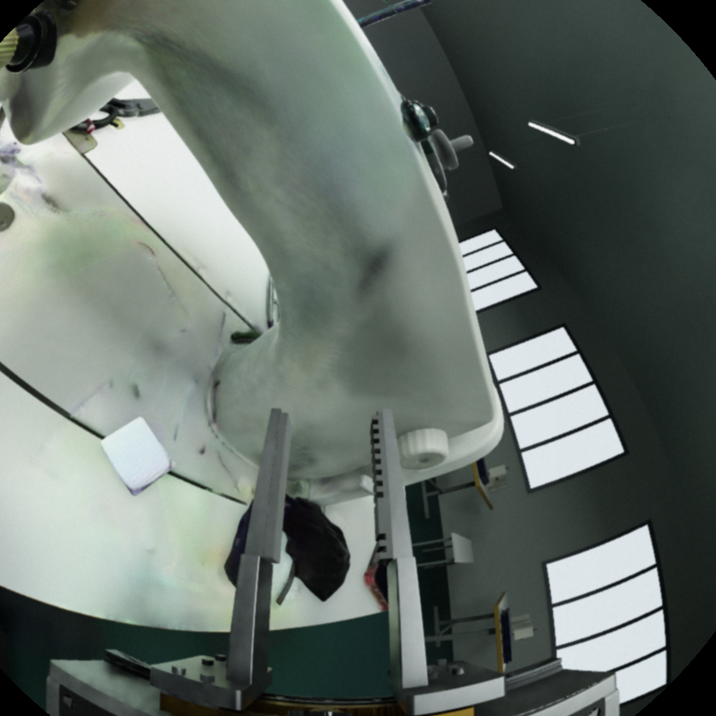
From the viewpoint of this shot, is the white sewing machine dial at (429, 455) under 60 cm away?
yes
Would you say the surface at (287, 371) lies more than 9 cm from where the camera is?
yes
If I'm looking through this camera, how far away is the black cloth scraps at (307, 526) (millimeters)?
278
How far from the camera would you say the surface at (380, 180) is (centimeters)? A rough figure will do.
10
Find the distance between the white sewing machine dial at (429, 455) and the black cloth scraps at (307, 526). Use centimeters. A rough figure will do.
14
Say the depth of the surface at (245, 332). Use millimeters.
308
